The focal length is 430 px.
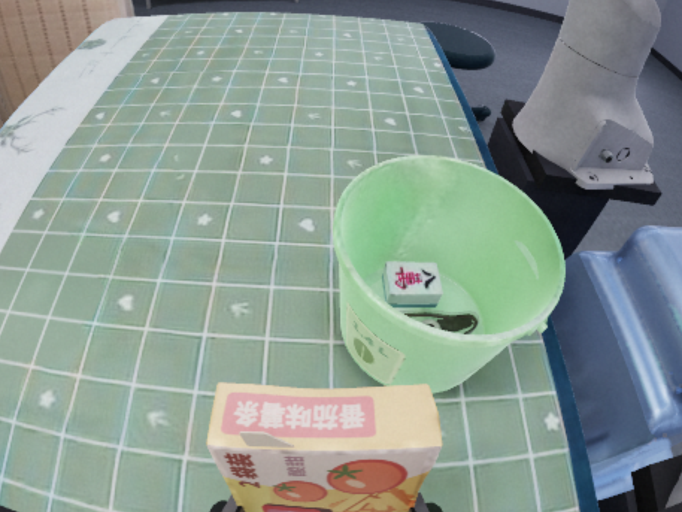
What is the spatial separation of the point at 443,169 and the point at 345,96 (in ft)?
0.993

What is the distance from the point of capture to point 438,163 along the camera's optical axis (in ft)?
0.972

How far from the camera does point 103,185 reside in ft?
1.333

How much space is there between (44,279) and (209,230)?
0.552 ft

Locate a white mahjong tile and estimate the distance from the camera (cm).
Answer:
(397, 281), 33.2 cm

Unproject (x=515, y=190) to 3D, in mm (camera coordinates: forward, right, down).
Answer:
(281, 124, -46)

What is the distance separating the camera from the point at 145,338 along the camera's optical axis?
0.306 meters

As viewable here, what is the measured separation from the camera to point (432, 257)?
362mm

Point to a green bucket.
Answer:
(521, 275)

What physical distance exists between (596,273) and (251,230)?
40.5 centimetres

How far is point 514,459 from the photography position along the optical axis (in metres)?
0.270

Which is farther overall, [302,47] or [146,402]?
[302,47]

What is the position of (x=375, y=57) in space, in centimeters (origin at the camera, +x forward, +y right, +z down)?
(64.3, 5.7, -32.5)

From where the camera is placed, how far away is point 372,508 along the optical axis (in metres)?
0.142

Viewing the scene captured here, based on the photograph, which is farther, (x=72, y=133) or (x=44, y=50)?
(x=44, y=50)

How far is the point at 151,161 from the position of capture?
1.428 ft

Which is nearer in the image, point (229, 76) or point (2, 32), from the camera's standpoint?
point (229, 76)

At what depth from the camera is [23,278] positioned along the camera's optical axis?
32.3cm

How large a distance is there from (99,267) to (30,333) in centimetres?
8.8
